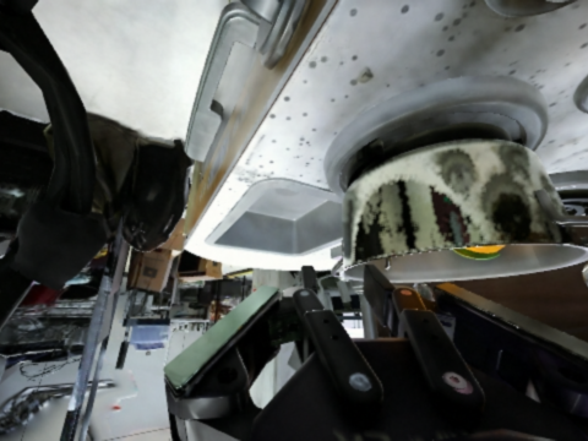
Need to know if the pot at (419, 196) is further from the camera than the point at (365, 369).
Yes.
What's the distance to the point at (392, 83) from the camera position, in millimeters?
123 millimeters.
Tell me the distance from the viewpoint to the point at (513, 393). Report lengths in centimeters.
7.0 centimeters.
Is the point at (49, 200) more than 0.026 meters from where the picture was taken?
Yes.
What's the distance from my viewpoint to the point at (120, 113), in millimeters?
877 millimeters.
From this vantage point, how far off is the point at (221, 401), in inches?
2.6 inches.
